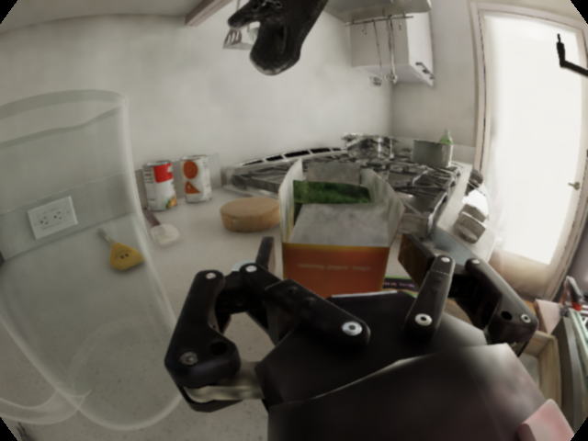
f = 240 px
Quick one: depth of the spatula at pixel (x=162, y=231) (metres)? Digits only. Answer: 0.402
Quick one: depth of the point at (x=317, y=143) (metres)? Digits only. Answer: 1.046
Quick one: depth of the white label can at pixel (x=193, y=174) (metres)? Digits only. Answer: 0.544
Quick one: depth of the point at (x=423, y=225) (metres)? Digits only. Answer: 0.348
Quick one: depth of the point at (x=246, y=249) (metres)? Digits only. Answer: 0.358
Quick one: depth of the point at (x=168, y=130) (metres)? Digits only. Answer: 0.565
